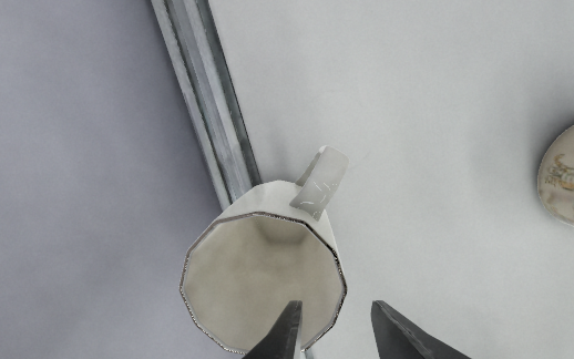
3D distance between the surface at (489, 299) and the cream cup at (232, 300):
257 mm
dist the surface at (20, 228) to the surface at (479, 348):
381 mm
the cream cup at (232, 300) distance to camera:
160 mm
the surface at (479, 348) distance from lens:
247 mm
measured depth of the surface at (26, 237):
117 mm
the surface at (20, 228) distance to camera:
116 mm
